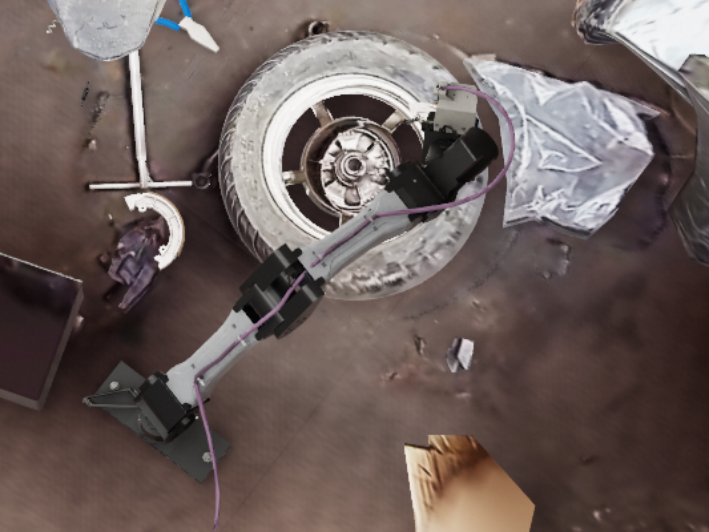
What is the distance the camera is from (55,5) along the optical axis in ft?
13.392

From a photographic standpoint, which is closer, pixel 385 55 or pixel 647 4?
pixel 647 4

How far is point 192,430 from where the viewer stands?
4.388 m

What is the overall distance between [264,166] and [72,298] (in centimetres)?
34.6

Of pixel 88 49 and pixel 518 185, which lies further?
pixel 518 185

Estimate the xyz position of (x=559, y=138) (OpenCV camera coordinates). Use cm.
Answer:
(31.4, -19.5, 449.8)

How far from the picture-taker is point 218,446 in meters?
4.385

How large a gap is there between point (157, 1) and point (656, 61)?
701mm

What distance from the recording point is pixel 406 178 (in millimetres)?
4152

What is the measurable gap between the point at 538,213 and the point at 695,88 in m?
0.502

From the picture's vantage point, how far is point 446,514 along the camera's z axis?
419.8 centimetres

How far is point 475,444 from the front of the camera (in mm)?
4221

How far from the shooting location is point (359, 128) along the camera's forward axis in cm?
448.9

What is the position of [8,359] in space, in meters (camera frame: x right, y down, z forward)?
(-0.508, 0.138, 4.313)

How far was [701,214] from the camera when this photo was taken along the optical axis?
4.193 meters

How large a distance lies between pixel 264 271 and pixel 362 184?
432 mm
